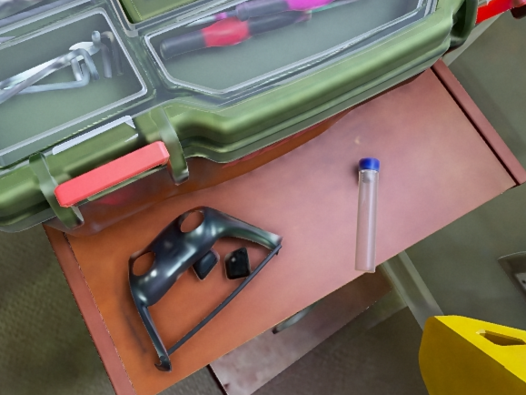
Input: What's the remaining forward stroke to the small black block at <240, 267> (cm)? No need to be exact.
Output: 25
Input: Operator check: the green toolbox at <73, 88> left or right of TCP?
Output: left
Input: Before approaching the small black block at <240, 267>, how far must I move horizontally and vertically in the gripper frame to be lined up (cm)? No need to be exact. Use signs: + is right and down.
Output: 4, 18
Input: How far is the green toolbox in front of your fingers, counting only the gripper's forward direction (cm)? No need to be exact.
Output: 16
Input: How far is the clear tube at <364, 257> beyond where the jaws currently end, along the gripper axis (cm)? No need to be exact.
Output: 25
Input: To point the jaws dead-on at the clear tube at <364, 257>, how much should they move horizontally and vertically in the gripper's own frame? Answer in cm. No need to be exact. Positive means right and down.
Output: 15, 17
